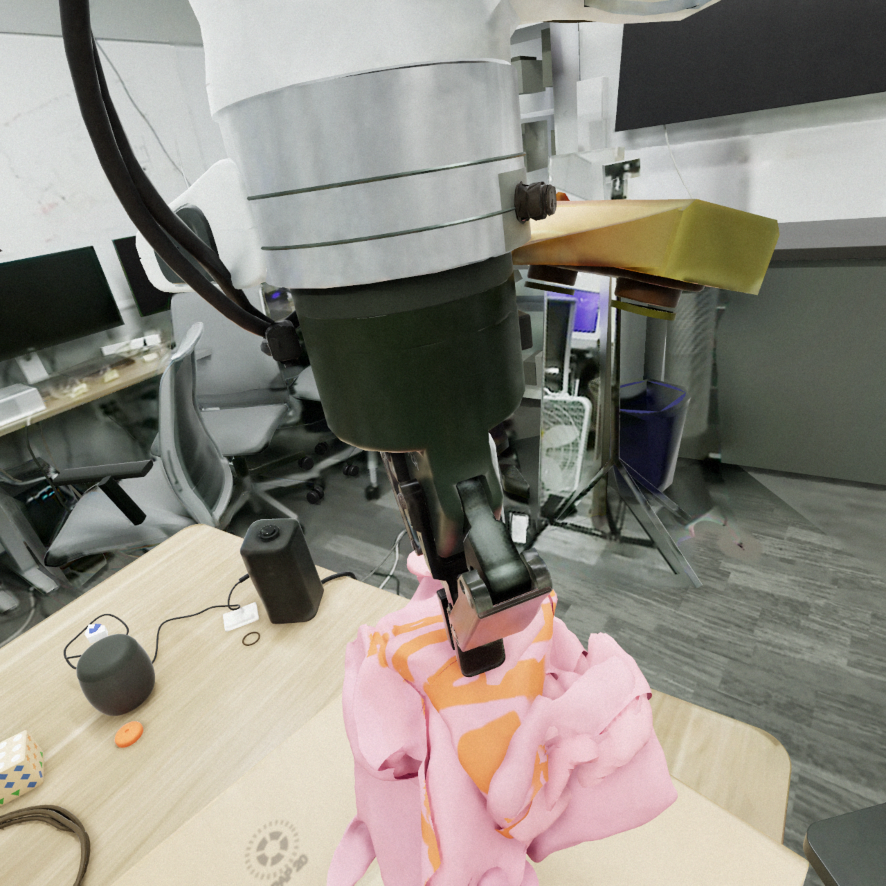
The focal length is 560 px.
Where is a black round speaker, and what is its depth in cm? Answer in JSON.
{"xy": [122, 660], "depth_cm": 83.1}
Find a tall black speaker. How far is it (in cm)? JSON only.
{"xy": [279, 587], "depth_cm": 94.5}
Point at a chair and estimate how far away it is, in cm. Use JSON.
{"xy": [127, 509], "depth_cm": 160.6}
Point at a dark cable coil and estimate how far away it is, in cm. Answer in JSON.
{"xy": [78, 828], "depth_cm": 70.0}
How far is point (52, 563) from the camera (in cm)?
165.4
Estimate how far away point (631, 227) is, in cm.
16.1
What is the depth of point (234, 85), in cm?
13.6
